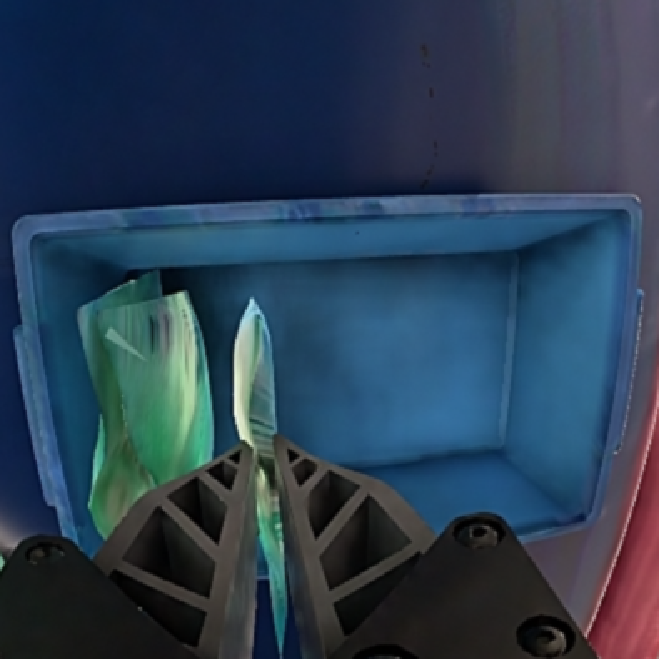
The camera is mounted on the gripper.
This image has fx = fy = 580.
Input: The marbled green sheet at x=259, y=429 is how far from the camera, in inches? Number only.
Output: 4.3
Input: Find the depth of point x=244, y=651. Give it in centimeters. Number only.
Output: 7.1
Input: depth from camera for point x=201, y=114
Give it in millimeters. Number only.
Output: 151
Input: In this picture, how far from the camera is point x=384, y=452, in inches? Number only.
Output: 7.3
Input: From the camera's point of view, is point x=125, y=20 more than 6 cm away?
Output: Yes
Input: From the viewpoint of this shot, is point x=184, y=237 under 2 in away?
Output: No
